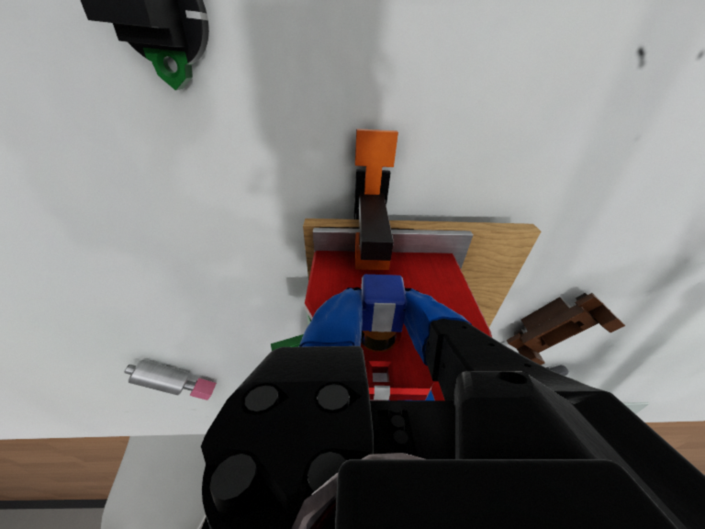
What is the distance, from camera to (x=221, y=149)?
0.167m

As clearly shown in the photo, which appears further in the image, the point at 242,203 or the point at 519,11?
the point at 242,203

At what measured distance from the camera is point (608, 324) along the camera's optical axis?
0.718 ft

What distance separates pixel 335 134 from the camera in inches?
6.38

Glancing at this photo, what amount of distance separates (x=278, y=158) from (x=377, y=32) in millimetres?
85

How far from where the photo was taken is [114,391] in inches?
14.38

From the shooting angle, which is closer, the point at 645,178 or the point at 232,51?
the point at 232,51

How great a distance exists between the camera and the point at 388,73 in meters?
0.143

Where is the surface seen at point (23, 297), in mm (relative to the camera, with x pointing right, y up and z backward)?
(-307, -30, -251)

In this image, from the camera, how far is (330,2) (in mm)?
126

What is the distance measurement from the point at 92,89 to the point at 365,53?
15.1 cm

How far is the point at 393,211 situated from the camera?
0.194m

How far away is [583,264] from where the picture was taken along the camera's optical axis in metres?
0.224

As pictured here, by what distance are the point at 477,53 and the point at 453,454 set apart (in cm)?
17.5

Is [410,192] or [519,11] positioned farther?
[410,192]

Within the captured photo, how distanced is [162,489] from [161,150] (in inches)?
52.02

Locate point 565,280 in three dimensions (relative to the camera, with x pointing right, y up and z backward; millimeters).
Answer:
(186, -14, -235)
